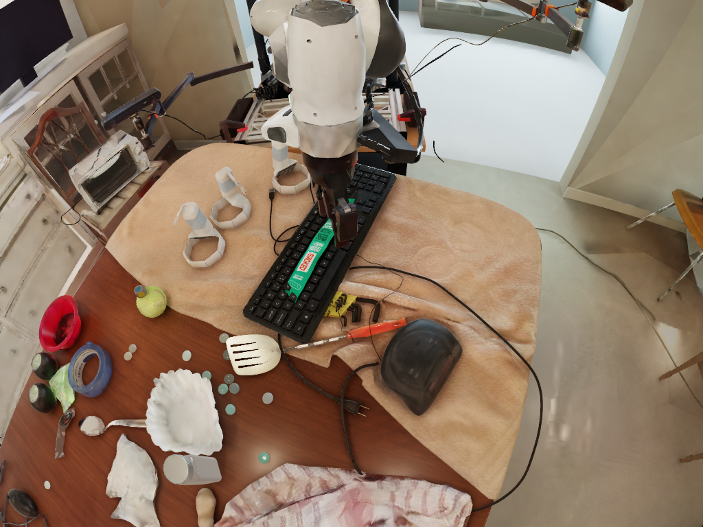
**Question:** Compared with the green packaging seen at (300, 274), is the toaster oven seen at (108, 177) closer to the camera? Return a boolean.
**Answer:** False

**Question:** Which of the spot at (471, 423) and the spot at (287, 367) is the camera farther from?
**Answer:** I think the spot at (287, 367).

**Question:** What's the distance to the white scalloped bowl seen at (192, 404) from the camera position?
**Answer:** Somewhere near 20.1 inches.

